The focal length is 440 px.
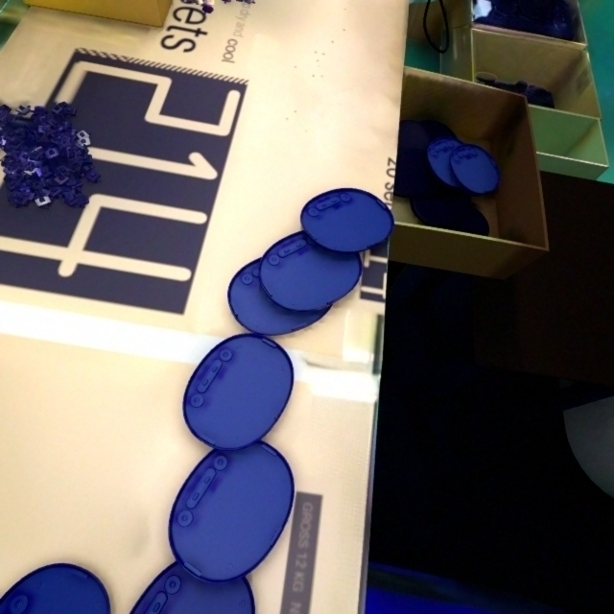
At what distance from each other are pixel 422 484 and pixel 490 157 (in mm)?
743

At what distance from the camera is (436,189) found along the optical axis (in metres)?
0.505

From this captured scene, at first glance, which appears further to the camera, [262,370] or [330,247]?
[330,247]

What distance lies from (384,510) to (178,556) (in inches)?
32.04

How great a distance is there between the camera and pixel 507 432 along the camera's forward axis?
1.064 meters

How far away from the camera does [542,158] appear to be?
1.139 meters

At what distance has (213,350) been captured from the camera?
0.301 m

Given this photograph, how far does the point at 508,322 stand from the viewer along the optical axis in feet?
2.205

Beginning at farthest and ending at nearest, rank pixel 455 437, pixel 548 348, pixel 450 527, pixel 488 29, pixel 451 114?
pixel 488 29 > pixel 455 437 > pixel 450 527 > pixel 548 348 > pixel 451 114

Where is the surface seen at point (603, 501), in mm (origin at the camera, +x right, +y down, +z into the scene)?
(645, 422, 947)

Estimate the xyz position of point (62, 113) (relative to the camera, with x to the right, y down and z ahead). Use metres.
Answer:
(-0.209, -0.165, 0.373)

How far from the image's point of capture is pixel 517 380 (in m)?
1.122

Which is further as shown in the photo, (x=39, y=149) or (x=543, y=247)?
(x=543, y=247)

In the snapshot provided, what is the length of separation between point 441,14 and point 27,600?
188.8 cm

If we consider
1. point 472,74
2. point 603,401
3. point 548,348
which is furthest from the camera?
point 472,74

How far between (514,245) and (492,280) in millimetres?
294

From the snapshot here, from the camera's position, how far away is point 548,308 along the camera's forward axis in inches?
27.19

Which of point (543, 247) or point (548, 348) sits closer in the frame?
point (543, 247)

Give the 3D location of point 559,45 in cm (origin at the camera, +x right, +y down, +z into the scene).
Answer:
(77.6, -80.3, 133.9)

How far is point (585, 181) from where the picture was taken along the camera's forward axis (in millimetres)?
813

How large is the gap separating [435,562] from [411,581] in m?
0.280

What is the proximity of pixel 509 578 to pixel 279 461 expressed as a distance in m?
0.931

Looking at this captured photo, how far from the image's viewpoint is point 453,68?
1253 millimetres
